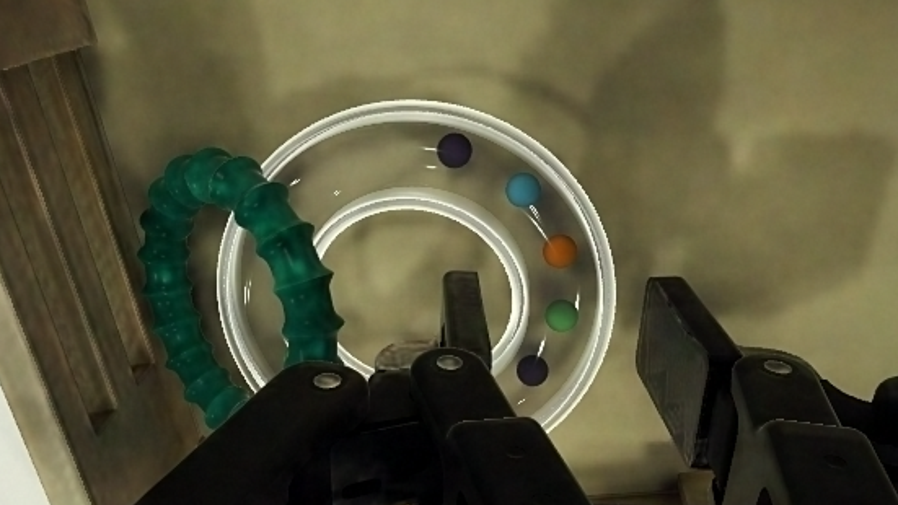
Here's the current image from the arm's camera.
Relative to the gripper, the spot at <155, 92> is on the left.
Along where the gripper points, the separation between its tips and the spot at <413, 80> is two centimetres.
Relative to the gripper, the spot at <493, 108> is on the left.
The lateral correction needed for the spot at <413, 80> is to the left.
